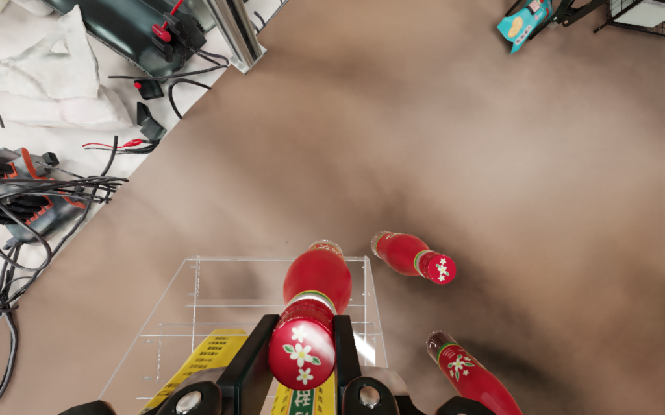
If you measured from the camera, would the red bottle at x=463, y=377 or the off-white crumpled sheet at x=52, y=78 be closer? Answer: red bottle
Guess how far the whitish elongated block at x=36, y=114 is from the lens. Measure in meters. Digits only. Answer: 0.321
Is the camera more than 0.17 m away from pixel x=591, y=301? (Y/N) Answer: Y
camera to pixel x=384, y=305 distance pls
Measure in meters. Digits only. Answer: 0.354
distance camera pixel x=272, y=20
Measure in meters. Digits only. Answer: 0.383
Is pixel x=593, y=7 less than 0.1 m out from the lens? (Y/N) Answer: N
